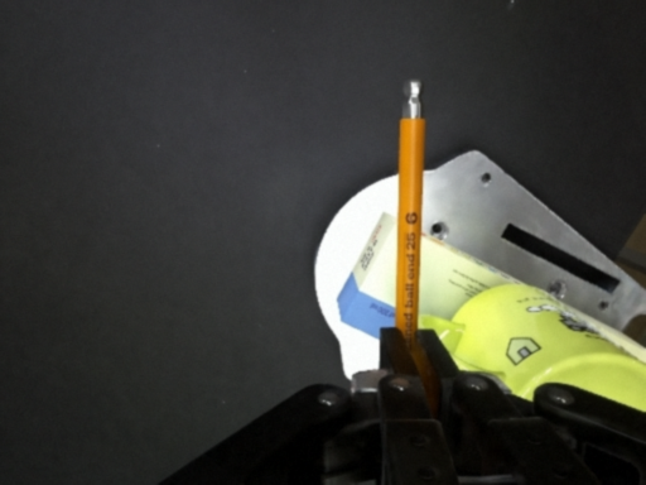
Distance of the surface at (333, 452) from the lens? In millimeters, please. 114 millimeters
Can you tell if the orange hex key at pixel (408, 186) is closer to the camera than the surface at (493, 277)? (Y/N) Y
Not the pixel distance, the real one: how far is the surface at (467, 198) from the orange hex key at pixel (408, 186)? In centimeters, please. 20.2 centimeters
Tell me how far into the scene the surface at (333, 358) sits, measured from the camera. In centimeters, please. 39.0 centimeters
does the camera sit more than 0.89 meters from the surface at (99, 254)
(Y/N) N
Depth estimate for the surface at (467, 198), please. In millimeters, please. 342 millimeters
